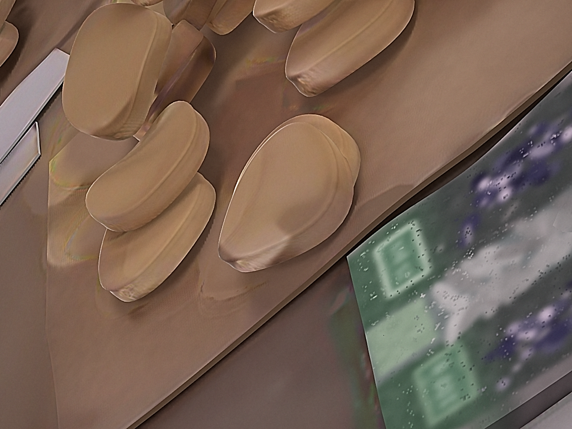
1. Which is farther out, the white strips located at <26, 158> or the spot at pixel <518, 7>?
the white strips located at <26, 158>
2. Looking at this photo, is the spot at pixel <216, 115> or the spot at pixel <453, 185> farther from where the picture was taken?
the spot at pixel <216, 115>
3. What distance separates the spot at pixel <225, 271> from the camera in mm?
819 millimeters
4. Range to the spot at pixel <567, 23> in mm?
717 millimeters
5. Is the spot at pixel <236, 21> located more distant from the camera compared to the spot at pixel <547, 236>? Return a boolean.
true
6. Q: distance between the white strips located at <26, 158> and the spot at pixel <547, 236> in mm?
553 millimeters
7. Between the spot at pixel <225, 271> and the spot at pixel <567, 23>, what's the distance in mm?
236 millimeters
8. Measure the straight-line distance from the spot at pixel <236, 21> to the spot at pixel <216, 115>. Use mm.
69 millimeters
